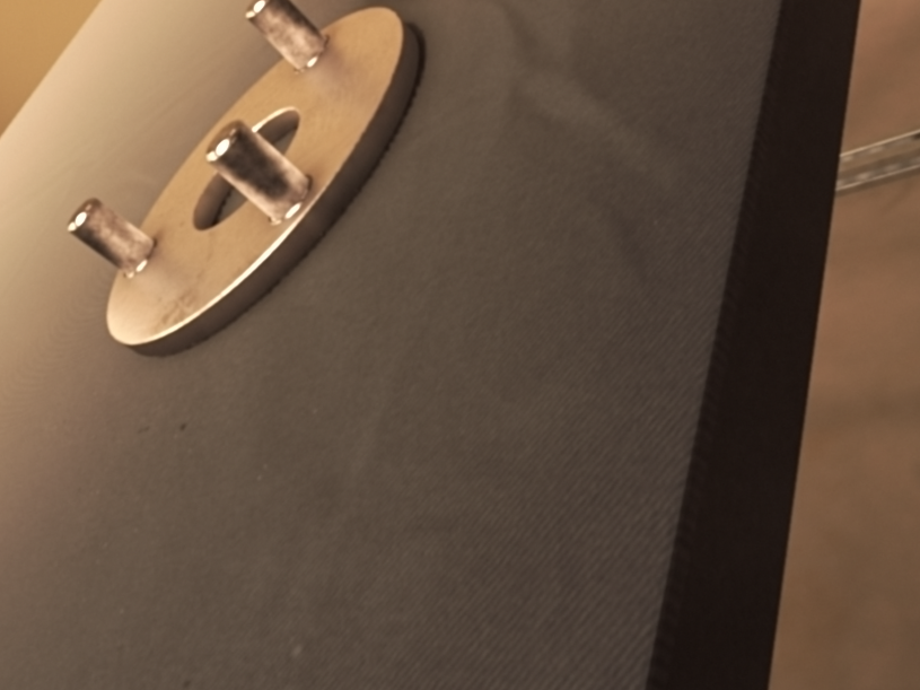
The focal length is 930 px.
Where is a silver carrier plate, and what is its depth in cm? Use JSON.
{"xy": [176, 273], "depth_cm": 29.0}
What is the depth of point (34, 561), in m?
0.26
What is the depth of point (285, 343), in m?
0.23
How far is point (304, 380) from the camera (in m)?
0.21
